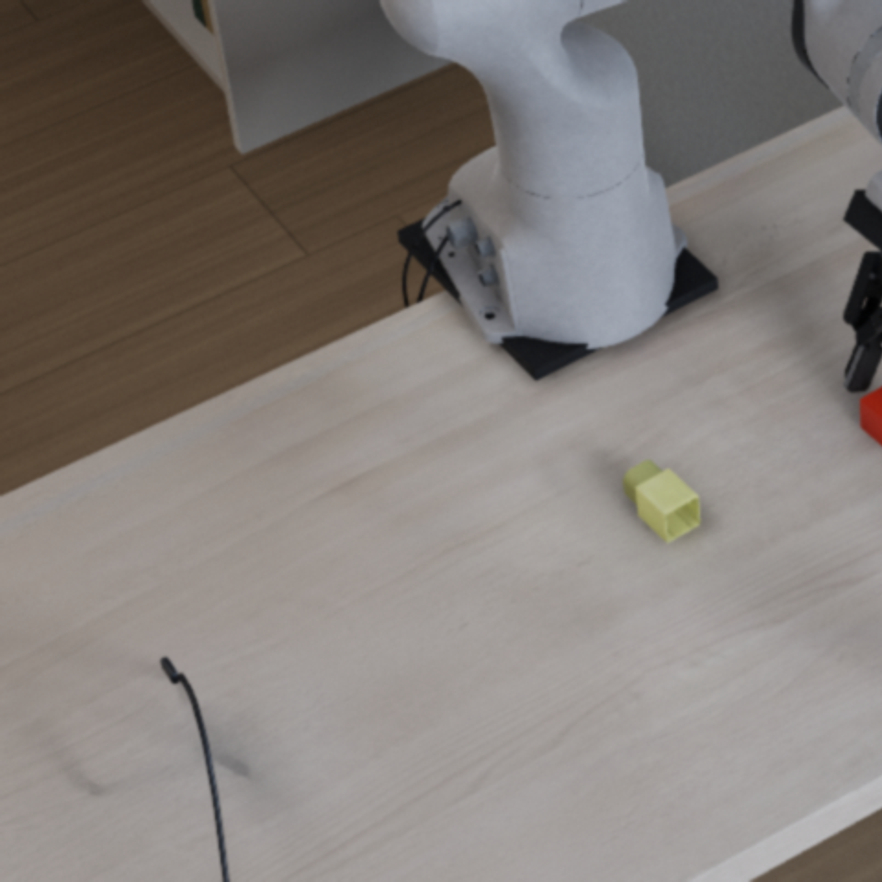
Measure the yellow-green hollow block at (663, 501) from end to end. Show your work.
Real size ≈ 6.3 cm
Edge pixels: (630, 470), (693, 529)
Size in pixels = √((693 - 630)² + (529 - 470)²) = 86 px
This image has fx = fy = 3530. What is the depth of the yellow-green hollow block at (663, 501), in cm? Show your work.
Depth = focal length × real size / size in pixels = 3530 × 6.3 / 86 = 258.6 cm
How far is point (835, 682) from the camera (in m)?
2.47
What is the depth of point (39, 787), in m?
2.44
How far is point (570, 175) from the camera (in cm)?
261.0
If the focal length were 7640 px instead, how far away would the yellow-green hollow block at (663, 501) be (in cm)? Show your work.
Depth = focal length × real size / size in pixels = 7640 × 6.3 / 86 = 559.7 cm
